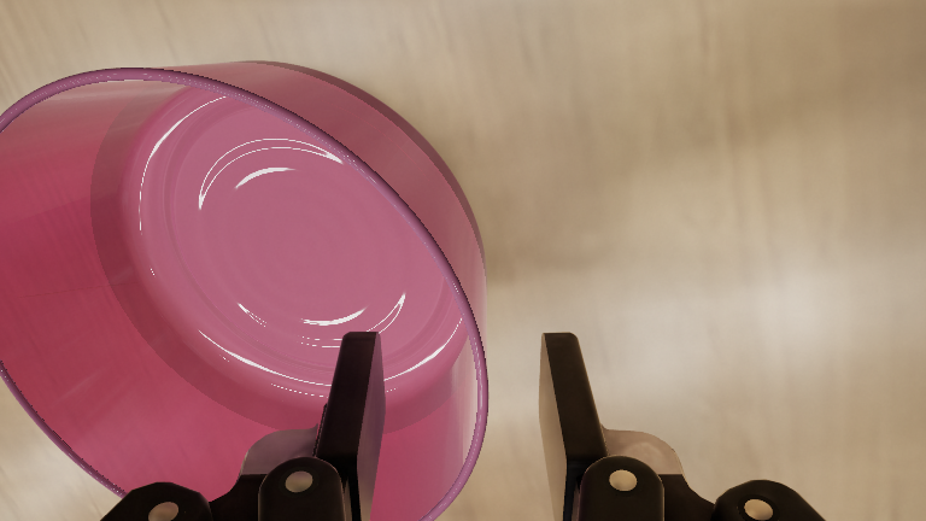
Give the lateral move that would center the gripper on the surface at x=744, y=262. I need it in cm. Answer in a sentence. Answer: To be in line with the surface at x=744, y=262, the fingertips should slide 6.2 cm right.
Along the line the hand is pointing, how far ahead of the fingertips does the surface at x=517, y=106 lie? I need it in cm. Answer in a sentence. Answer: The axial distance from the jaws to the surface at x=517, y=106 is 3.6 cm.
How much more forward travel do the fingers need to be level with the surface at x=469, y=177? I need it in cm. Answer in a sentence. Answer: Depth-wise, along the approach, the surface at x=469, y=177 lies in front of the fingers by 3.9 cm.
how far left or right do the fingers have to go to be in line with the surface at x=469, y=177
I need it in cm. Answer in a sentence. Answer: Relative to the jaws, the side-to-side position of the surface at x=469, y=177 is 0.2 cm right.
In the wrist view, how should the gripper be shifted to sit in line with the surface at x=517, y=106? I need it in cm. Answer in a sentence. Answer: Before approaching the surface at x=517, y=106, the arm must first move 1.2 cm right and 4.2 cm up.
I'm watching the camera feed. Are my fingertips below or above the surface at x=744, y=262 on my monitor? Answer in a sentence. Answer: The fingertips appear below the surface at x=744, y=262 in the shot.
